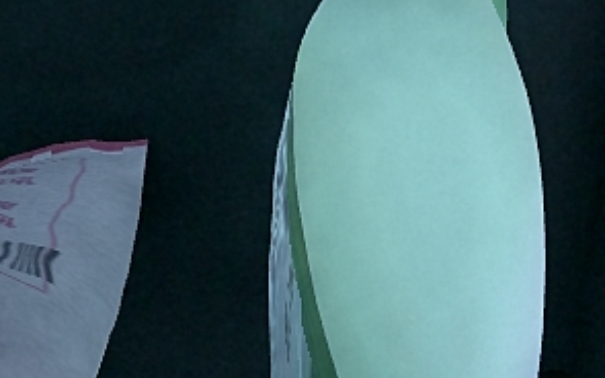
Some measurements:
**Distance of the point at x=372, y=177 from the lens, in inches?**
6.1 in

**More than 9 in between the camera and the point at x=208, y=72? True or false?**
true

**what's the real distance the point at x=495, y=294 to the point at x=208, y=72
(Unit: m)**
0.189 m

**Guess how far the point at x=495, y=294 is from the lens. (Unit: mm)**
182 mm

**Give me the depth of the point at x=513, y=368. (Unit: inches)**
7.6 in

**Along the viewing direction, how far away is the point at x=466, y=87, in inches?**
7.0 in

